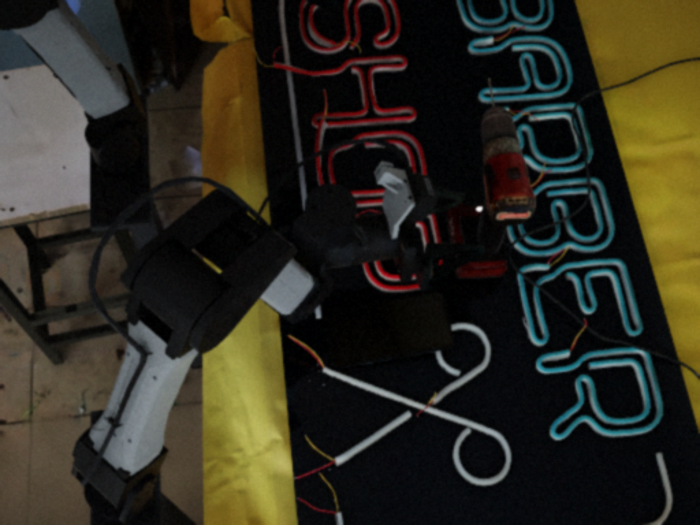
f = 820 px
Query: Which is closer to the camera if you compare the black phone at pixel <368, 341> and the red black cordless drill at pixel <509, 192>? Tell me briefly.
Result: The red black cordless drill, I think.
Query: Tell me: point <472, 174> or point <30, 167>, which is nearer the camera? Tell me briefly.
Result: Point <472, 174>, by the look of it.
Query: What's the camera depth reading for point <136, 412>? Tell me briefly.
Result: Maybe 769 millimetres.
Query: What's the length of the vector from the red black cordless drill at pixel <509, 192> to point <312, 267>? Tell me briefly.
Result: Roughly 237 millimetres.
Query: What depth would a depth sensor at the camera report for point <208, 219>? Tell me briefly.
Result: Somewhere near 715 millimetres.
